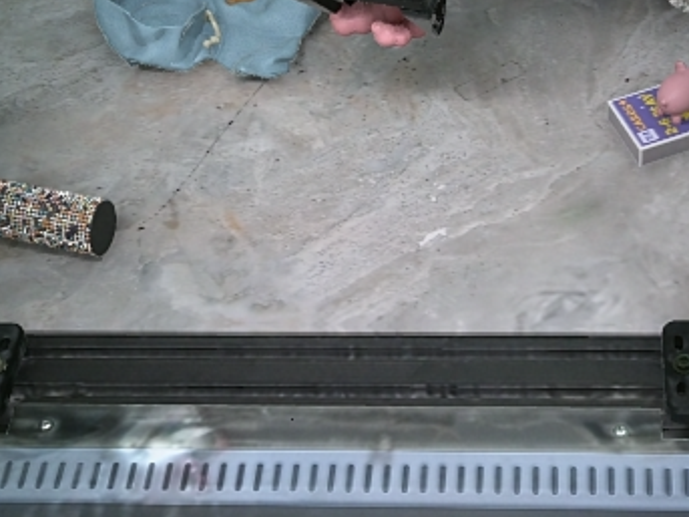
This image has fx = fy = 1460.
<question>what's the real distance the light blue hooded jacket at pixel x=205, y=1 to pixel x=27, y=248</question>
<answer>27.0 cm.</answer>
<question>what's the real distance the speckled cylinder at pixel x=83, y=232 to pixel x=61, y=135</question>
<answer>14.1 cm.</answer>
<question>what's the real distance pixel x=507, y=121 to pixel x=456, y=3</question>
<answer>14.5 cm.</answer>
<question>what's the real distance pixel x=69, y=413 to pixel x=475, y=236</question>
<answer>28.8 cm.</answer>
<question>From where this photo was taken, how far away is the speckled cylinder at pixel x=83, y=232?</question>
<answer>98.9 cm.</answer>
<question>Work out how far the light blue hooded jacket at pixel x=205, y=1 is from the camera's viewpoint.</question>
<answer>117.6 cm.</answer>
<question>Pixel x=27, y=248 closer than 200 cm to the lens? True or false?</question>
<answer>True.</answer>
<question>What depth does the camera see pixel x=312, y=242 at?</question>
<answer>100.1 cm.</answer>
